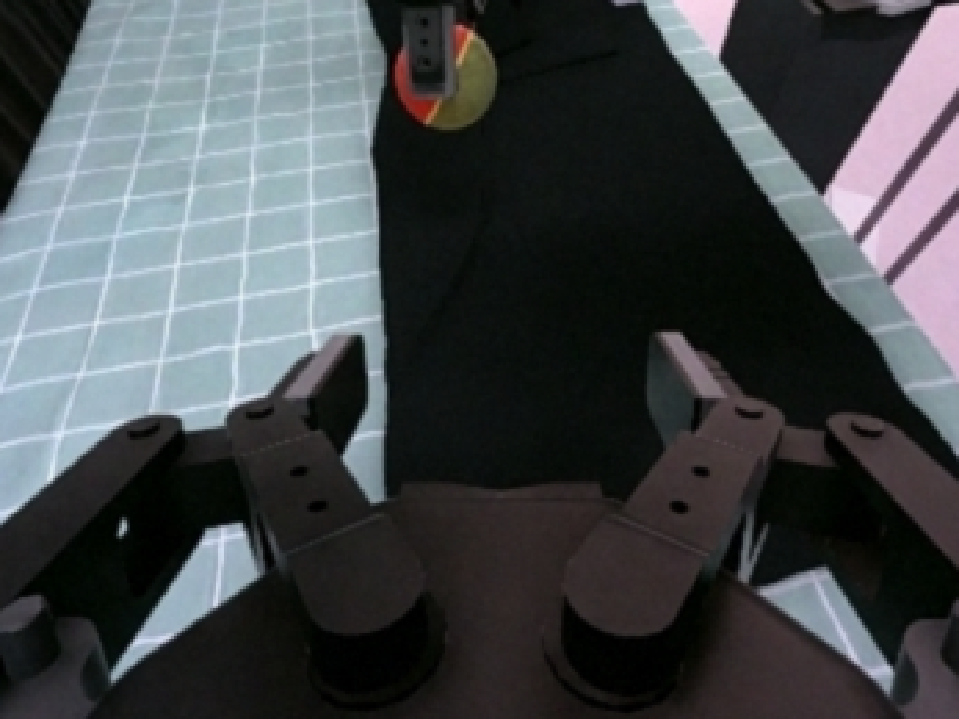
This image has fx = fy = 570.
1. right of the claw: the surface at column 645, row 64?
[a] No [b] Yes
[b] Yes
2. Please estimate how far the surface at column 645, row 64 lies ahead of the gripper tips along its pointing axis.
[a] 40.0 cm [b] 83.0 cm
[a] 40.0 cm
3. vertical offset, wrist-cam image, gripper line to the surface at column 645, row 64
[a] up: 10.1 cm [b] down: 10.1 cm
[a] up: 10.1 cm
